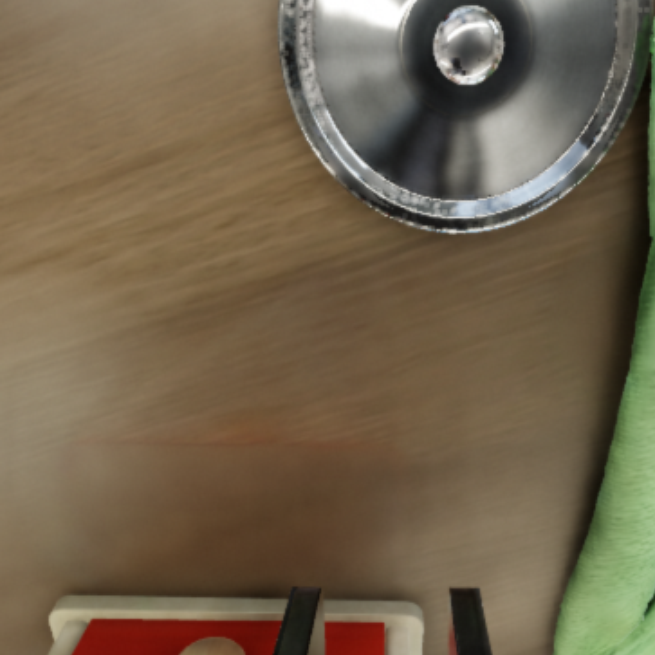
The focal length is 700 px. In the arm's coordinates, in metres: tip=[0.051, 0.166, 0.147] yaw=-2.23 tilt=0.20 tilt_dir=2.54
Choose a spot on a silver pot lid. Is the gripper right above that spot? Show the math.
Silver pot lid: pixel (500, 62)
Spot straight below the gripper: (388, 442)
Offset right in the image ≈ 0.031 m
Offset up in the image ≈ 0.119 m
Image right, in the arm's axes = (cos(yaw), sin(yaw)) = (cos(-2.23), sin(-2.23)) = (-0.612, -0.790)
Image up, in the arm's axes = (-sin(yaw), cos(yaw)) = (0.790, -0.612)
Move = offset right * image right + offset up * image up = 0.031 * (-0.612, -0.790) + 0.119 * (0.790, -0.612) = (0.075, -0.097) m
Target = tip + move = (0.051, 0.166) + (0.075, -0.097) = (0.126, 0.069) m
Length of the move = sqrt(0.075^2 + (-0.097)^2) = 0.123 m
Lined up (within 0.02 m)? 0.123 >= 0.02, so no
